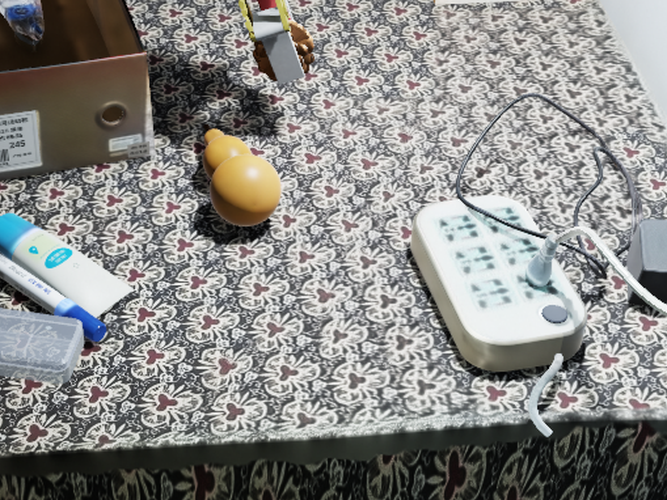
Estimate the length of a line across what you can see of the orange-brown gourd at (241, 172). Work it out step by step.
Real size ≈ 5.2 cm
Edges: (209, 179), (272, 166)
Size in pixels = √((272 - 209)² + (179 - 166)²) = 64 px
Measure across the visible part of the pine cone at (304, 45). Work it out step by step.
Real size ≈ 4.0 cm
Edges: (296, 21), (311, 63)
Size in pixels = √((311 - 296)² + (63 - 21)²) = 45 px
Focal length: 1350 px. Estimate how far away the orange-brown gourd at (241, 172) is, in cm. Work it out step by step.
Distance from the camera = focal length × real size / size in pixels = 1350 × 5.2 / 64 = 109.7 cm
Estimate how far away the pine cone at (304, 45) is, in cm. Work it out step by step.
Distance from the camera = focal length × real size / size in pixels = 1350 × 4.0 / 45 = 120.0 cm
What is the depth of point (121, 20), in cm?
118.0
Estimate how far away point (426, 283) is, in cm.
104.7
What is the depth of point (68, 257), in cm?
104.2
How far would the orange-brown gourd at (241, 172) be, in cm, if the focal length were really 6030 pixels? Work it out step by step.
Distance from the camera = focal length × real size / size in pixels = 6030 × 5.2 / 64 = 489.9 cm
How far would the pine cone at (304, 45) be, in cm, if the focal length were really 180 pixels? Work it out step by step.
Distance from the camera = focal length × real size / size in pixels = 180 × 4.0 / 45 = 16.0 cm
